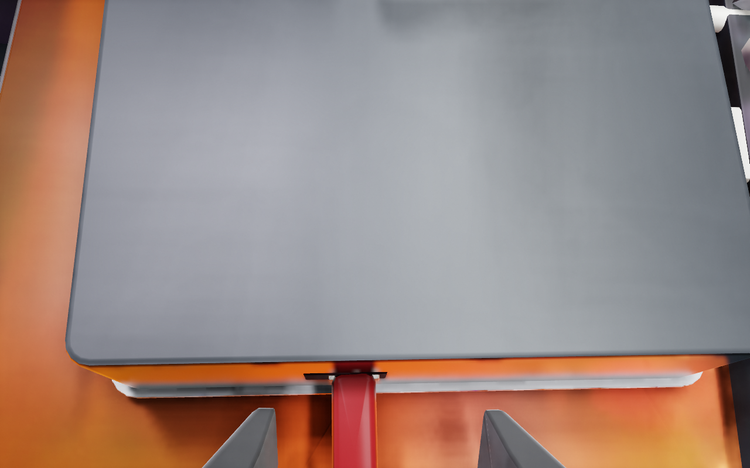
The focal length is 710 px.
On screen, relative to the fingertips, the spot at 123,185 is higher.
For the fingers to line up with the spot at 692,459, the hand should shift 6cm right.
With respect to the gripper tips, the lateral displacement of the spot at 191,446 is 3cm left.
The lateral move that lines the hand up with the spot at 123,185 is 4cm left.
